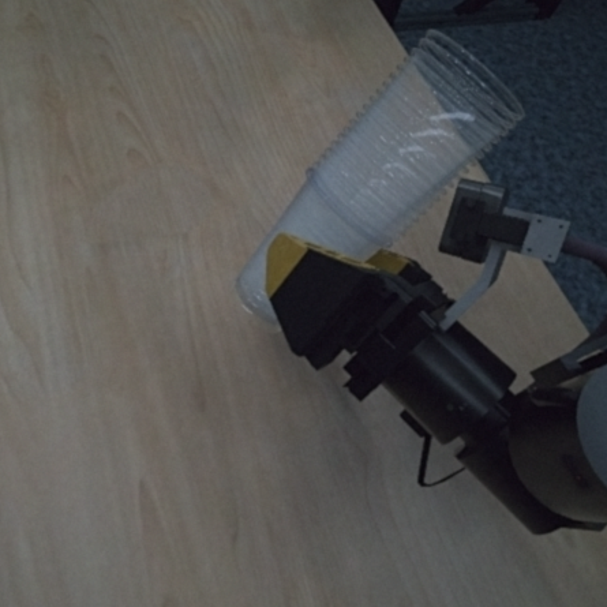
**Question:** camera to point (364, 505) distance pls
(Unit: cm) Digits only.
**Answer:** 36.6

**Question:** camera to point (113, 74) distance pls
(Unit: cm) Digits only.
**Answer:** 48.8

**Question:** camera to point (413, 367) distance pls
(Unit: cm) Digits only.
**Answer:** 26.8

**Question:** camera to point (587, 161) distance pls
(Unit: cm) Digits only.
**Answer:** 148.3

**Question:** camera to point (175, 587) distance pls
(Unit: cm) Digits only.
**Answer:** 32.0

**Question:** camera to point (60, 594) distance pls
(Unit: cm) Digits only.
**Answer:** 30.5

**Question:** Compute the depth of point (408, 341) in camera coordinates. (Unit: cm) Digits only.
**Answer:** 24.5

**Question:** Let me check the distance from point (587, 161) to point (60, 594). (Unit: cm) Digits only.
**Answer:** 163.4

